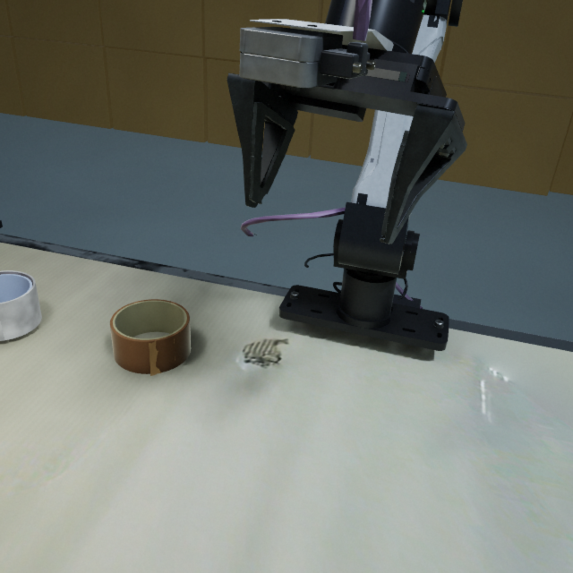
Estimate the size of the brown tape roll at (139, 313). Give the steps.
True size ≈ 8.4 cm
Opposite edges: (112, 339), (190, 335)
Size in the image = √((190 - 112)² + (339 - 335)²) = 78 px
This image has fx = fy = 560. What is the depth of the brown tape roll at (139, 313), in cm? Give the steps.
Depth = focal length × true size / size in the image = 560 × 8.4 / 78 = 60.3 cm
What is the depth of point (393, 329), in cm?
64.7
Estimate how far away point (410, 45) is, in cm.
33.3
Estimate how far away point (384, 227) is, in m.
0.332
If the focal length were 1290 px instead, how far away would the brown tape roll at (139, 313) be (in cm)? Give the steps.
Depth = focal length × true size / size in the image = 1290 × 8.4 / 78 = 138.9 cm
